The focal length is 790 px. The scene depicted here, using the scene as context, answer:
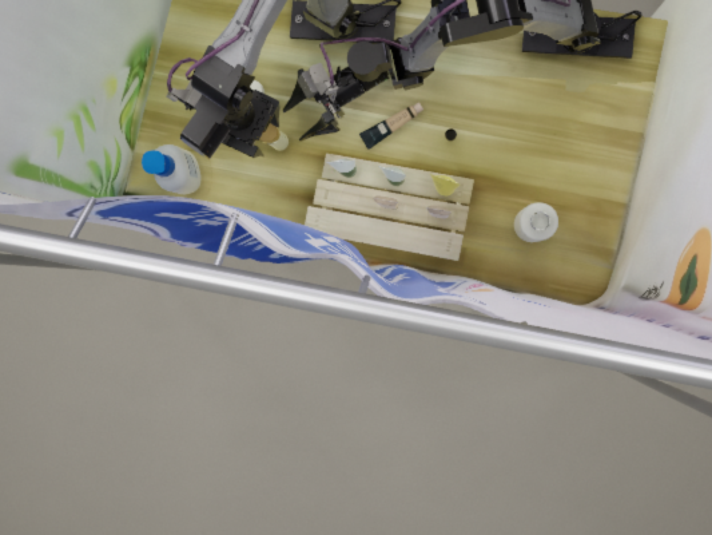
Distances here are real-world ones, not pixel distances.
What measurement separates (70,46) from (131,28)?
22.9cm

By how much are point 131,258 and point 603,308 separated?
1.040 metres

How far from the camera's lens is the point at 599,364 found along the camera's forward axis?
0.526 m

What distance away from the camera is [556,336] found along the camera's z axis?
527mm

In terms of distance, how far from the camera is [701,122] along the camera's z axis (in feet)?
3.790

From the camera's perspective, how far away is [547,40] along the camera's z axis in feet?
4.972

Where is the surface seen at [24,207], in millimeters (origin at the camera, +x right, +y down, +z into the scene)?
(-265, -48, 631)

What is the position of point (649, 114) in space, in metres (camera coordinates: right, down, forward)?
(0.568, -0.296, 1.515)

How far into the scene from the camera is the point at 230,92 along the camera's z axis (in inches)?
45.97

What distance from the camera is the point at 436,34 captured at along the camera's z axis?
4.076ft

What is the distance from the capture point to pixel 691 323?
0.924m

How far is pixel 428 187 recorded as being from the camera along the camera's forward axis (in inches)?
59.77

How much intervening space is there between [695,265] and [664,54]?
620mm

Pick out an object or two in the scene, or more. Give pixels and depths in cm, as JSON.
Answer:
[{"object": "foundation tube", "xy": [368, 135], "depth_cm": 156.5}, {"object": "white round bottle", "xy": [526, 225], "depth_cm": 141.0}]

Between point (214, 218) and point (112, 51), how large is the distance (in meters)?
0.756

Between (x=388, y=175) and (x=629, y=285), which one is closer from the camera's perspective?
(x=629, y=285)

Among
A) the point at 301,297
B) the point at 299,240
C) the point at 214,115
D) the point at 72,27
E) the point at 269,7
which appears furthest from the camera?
the point at 72,27

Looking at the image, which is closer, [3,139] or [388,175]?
[3,139]
